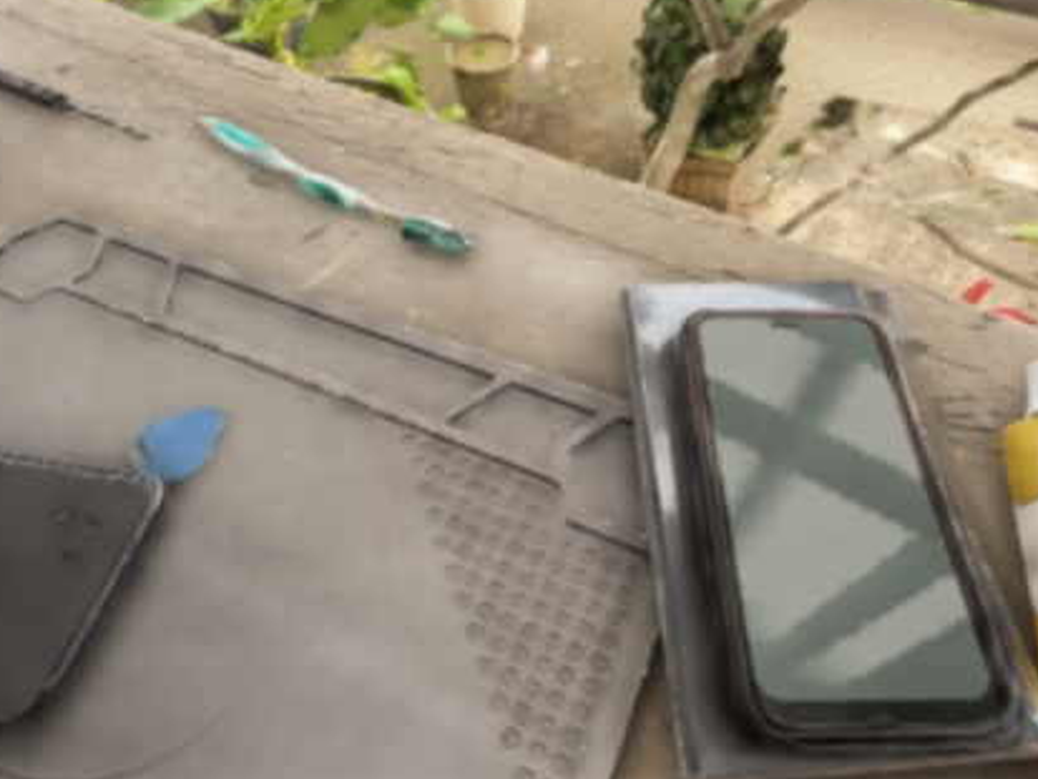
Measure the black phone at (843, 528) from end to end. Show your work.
Real size ≈ 14.5 cm
Edge pixels: (814, 309), (872, 735)
Apparent size = √((872 - 814)² + (735 - 309)²) = 430 px
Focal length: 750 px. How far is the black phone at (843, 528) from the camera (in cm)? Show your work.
Depth = focal length × real size / apparent size = 750 × 14.5 / 430 = 25.3 cm
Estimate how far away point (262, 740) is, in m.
0.22
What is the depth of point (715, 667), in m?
0.22
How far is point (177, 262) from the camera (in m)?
0.35
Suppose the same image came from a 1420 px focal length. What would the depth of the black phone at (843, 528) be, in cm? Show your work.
Depth = focal length × real size / apparent size = 1420 × 14.5 / 430 = 47.9 cm
